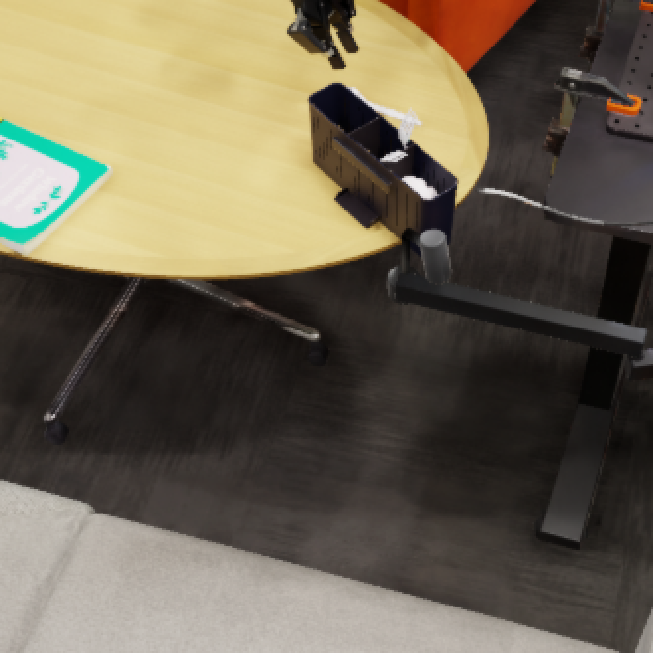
Where along the depth axis is pixel (66, 283), counting from the camera? I need it in meters. Answer in JSON. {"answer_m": 2.44}
What's the camera's distance to pixel (131, 493)? I need it in meters. Answer in JSON. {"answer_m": 2.14}
I need to know which is nearer the camera, pixel (513, 14) or pixel (246, 262). Answer in JSON. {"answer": "pixel (246, 262)"}
ok so pixel (650, 289) and pixel (149, 153), which one is further away from the camera in this shot
Answer in JSON. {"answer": "pixel (650, 289)"}
Range to pixel (30, 52)? I need it in meters. Answer in JSON. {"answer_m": 2.03}
Next, the distance between pixel (149, 153) and pixel (513, 14). I need it in meters. Answer in JSON. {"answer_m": 1.05}
